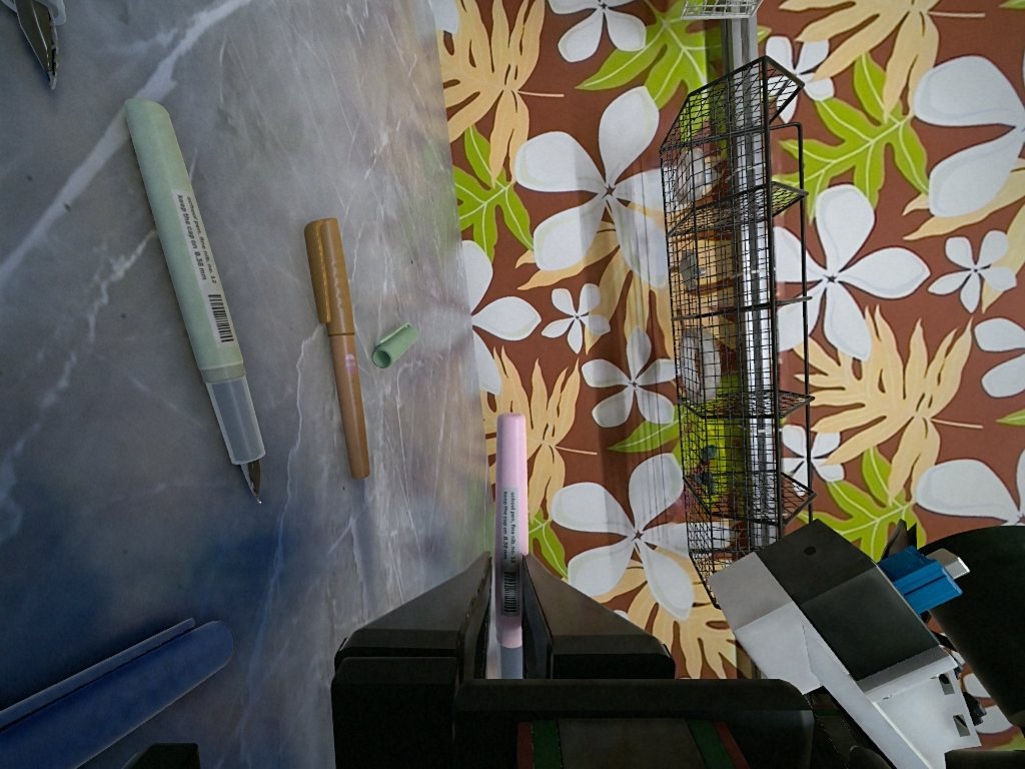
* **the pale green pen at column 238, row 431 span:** 122 millimeters
